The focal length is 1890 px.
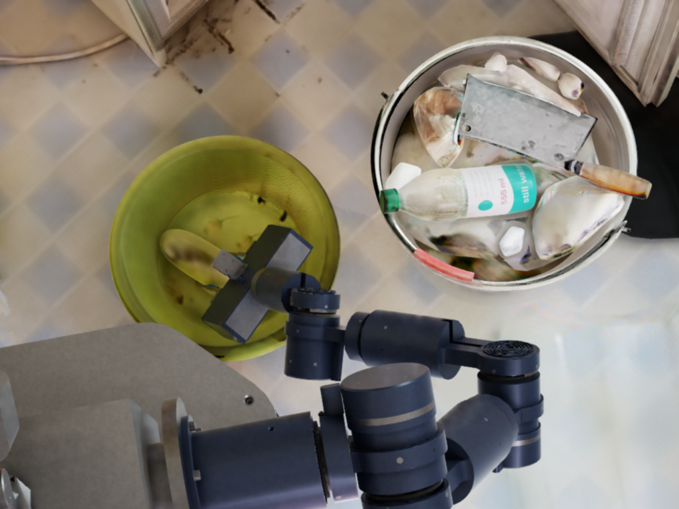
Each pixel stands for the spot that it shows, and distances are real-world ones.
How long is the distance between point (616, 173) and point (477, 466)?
0.487m

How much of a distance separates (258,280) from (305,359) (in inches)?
6.47

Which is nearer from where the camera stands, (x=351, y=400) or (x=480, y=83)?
(x=351, y=400)

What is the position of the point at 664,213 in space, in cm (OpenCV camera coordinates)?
(44.6, -5.7, 259.4)

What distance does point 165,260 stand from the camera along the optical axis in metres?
2.666

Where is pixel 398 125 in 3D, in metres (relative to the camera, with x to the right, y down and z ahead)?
(0.077, -0.168, 2.461)

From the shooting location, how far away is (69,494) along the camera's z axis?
1853mm

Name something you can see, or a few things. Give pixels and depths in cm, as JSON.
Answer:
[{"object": "long cream-white slab", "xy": [504, 79], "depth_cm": 242.2}, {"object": "clear plastic bottle", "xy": [449, 190], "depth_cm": 234.5}, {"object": "steel cleaver", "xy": [509, 128], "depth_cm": 238.1}]

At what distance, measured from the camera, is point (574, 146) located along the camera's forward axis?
2.373m

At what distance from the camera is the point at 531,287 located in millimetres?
2346

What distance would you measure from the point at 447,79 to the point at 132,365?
0.557m

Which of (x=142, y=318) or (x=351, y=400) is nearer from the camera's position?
(x=351, y=400)

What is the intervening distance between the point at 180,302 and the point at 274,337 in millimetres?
190

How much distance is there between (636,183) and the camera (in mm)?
2325

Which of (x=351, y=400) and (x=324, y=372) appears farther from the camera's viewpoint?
(x=324, y=372)

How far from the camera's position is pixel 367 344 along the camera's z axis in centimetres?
227.6

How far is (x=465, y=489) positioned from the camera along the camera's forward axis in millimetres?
2031

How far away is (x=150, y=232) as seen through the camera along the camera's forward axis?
2.630 meters
